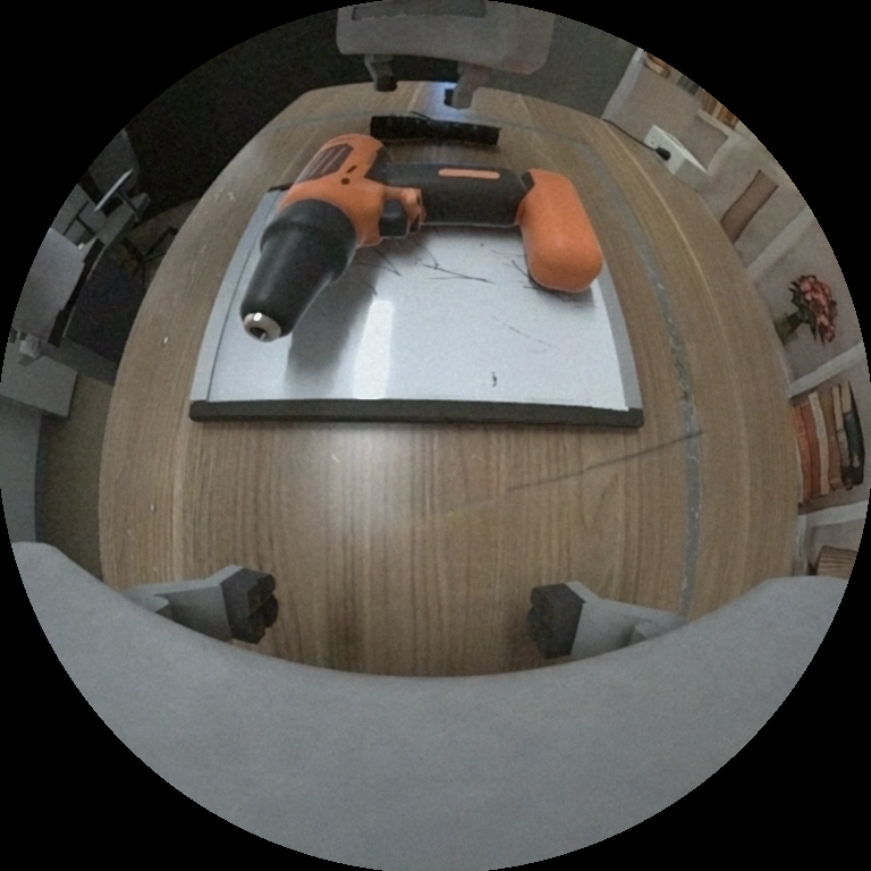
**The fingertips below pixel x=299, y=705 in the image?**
No.

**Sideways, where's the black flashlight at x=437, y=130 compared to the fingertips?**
0.017 metres to the right, approximately.

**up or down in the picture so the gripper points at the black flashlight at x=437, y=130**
Shift up.

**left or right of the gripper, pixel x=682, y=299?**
Easy: right.

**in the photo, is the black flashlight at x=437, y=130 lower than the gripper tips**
No.

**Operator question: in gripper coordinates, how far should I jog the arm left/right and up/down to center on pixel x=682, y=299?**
To center pixel x=682, y=299 on the tool axis, the gripper moves 0.244 metres to the right and 0.182 metres up.

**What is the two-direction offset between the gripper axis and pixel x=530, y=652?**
Go 0.069 metres to the right and 0.072 metres down.

